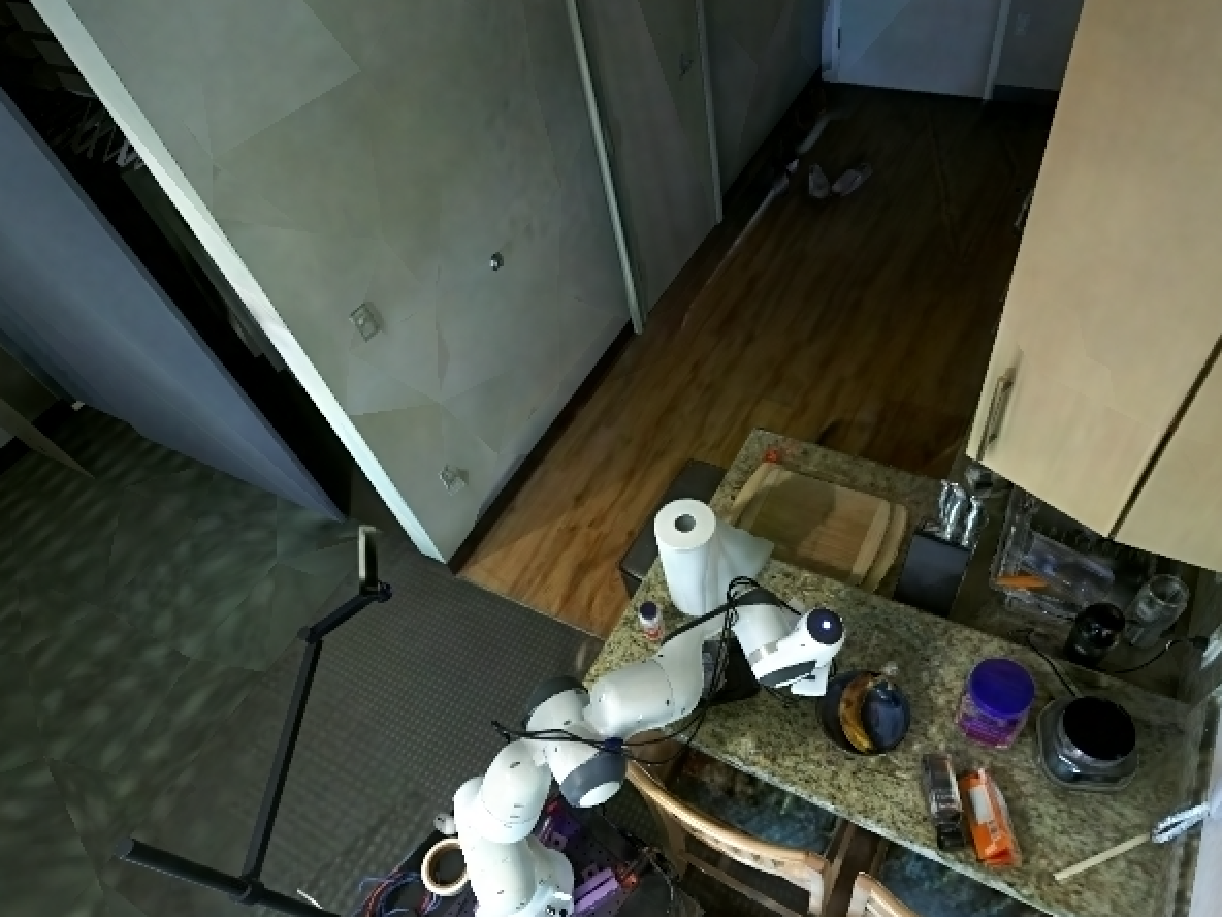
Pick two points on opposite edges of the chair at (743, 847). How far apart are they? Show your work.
Real span ≈ 47.9 cm
Edge pixels: (646, 801), (831, 888)
Span in pixels = √((831 - 646)² + (888 - 801)²) = 204 px
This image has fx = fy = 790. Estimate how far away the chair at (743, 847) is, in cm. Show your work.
Depth = focal length × real span / span in pixels = 790 × 47.9 / 204 = 185.5 cm
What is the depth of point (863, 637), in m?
1.777
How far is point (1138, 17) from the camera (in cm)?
81.9
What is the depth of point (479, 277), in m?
2.794
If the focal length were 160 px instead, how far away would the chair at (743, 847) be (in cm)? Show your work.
Depth = focal length × real span / span in pixels = 160 × 47.9 / 204 = 37.6 cm
